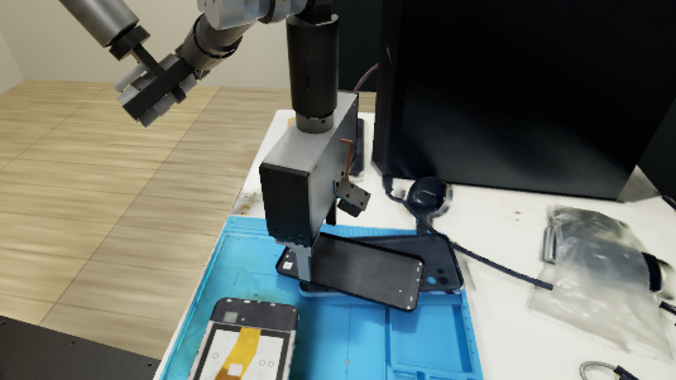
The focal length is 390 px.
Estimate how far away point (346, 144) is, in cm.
40.8
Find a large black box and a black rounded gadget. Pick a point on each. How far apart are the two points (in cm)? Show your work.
Large black box: pixel (494, 15), depth ≈ 44.4 cm
Black rounded gadget: pixel (423, 193), depth ≈ 54.9 cm
Difference in the image plane ≈ 21.8 cm
Depth difference = 54.9 − 44.4 = 10.5 cm
Total distance = √(difference in the image plane² + depth difference²) = √(21.8² + 10.5²) = 24.2 cm
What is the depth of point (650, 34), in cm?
41.8
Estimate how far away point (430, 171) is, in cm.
58.9
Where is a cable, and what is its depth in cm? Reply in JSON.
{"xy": [584, 378], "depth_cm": 36.1}
